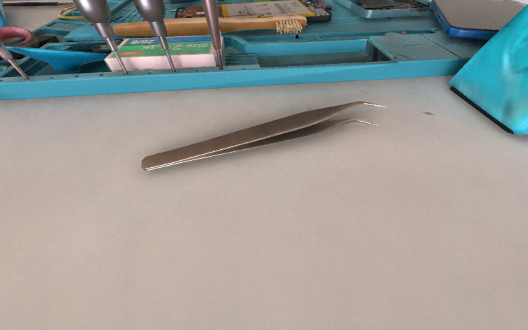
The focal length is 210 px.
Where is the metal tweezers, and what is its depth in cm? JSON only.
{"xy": [275, 132], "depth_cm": 9.9}
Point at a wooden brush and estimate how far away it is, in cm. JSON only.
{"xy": [295, 20], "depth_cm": 20.0}
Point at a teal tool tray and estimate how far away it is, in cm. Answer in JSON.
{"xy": [22, 89], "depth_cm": 13.2}
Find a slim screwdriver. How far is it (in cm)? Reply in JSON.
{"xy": [211, 14], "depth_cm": 11.3}
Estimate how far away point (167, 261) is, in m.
0.069
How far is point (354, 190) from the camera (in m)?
0.086
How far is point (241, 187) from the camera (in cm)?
8.8
